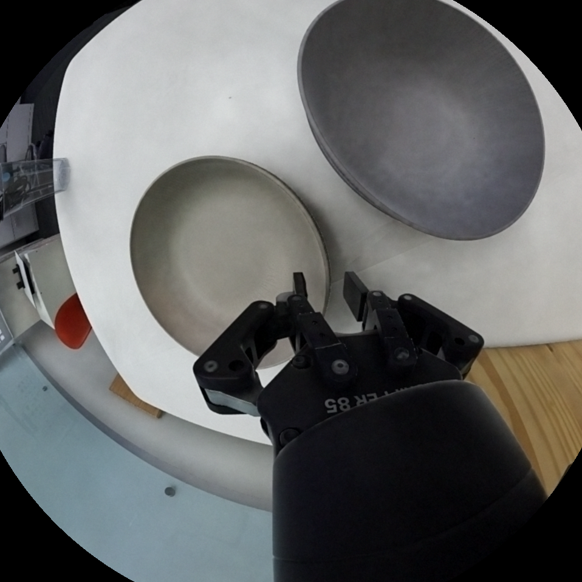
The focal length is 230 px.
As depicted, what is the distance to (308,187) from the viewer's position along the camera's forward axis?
0.20 m

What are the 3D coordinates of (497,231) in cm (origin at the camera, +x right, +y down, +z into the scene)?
(12.3, -3.5, 9.3)

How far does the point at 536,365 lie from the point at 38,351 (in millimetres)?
1876

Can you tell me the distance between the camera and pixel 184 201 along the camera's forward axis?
0.21m

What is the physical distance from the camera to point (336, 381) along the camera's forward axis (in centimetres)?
7.0

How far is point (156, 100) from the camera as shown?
0.567ft

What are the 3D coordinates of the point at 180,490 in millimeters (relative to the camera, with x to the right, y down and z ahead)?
(-249, 451, 332)

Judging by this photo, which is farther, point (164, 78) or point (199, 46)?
point (164, 78)

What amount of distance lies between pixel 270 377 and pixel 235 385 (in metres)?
0.26

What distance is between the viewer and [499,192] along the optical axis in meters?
0.10

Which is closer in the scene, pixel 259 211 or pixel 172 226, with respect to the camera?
pixel 259 211

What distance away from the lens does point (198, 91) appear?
165 millimetres

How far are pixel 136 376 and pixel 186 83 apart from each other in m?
0.59

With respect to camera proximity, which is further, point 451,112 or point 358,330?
point 358,330

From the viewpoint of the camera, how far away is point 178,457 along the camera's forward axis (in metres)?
0.43

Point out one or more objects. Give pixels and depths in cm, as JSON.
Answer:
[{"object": "grey bowl", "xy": [386, 52], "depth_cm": 9.6}, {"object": "clear cup", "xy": [55, 181], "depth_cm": 21.2}]

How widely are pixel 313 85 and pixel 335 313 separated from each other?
0.710ft

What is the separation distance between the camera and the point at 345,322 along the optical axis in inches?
10.01
